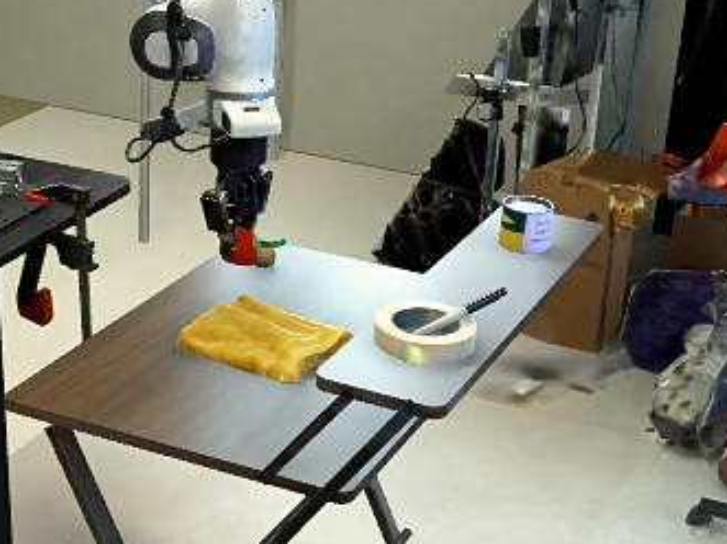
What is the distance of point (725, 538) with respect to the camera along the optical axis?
296.2 centimetres

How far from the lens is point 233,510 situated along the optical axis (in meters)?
2.936

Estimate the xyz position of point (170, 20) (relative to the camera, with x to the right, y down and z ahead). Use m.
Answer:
(-0.237, -0.308, 1.905)

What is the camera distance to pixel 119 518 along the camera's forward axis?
287.9 cm

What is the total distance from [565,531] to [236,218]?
4.009 ft

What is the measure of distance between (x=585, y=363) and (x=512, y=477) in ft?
1.964

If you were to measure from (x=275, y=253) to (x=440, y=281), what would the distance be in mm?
413

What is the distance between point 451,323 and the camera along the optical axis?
172.4 centimetres

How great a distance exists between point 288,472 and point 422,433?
1.615m

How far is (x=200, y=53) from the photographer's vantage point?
191.4 cm

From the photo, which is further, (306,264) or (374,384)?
(306,264)

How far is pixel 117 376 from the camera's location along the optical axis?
1866 mm

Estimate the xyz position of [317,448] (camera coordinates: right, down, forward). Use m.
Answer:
(-0.052, 0.198, 1.730)

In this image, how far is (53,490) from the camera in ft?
9.705

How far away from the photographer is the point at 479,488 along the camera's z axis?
3076 millimetres

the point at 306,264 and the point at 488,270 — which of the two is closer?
the point at 488,270
